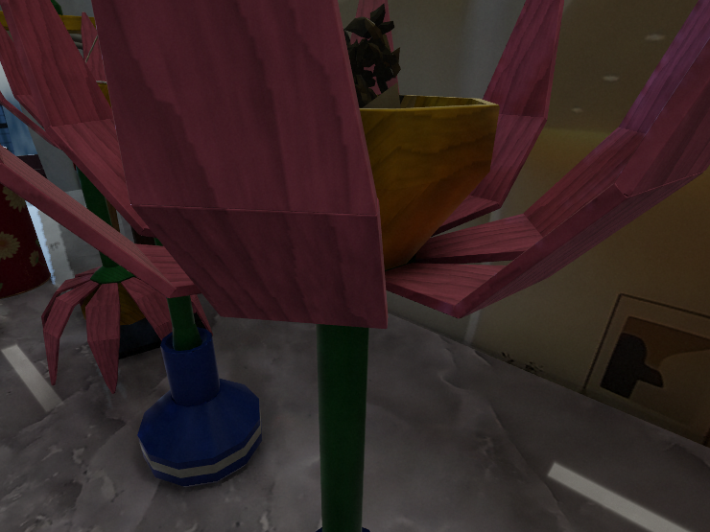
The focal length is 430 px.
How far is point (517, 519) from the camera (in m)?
0.274
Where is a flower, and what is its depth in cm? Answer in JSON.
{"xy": [256, 112], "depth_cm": 3.0}
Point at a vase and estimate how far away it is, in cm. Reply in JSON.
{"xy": [219, 438], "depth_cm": 28.7}
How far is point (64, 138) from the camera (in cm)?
8.6
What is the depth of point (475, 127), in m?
0.070
